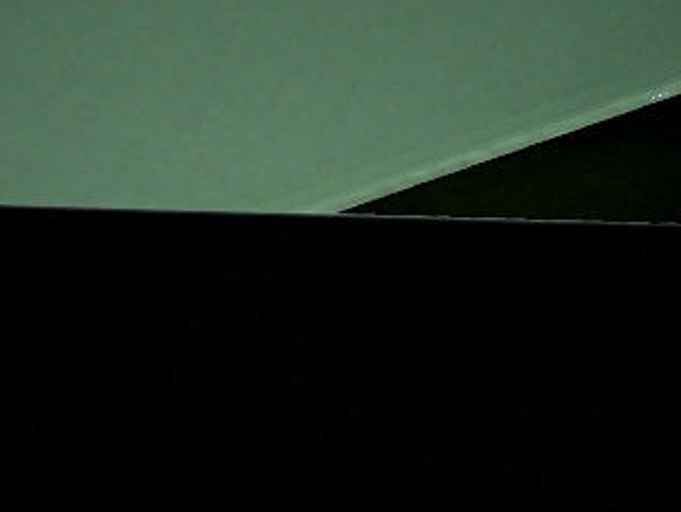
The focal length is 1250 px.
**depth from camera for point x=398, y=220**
around 7.3 cm

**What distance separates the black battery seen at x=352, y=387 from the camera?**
around 7.1 cm

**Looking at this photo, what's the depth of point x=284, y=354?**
around 7.1 cm

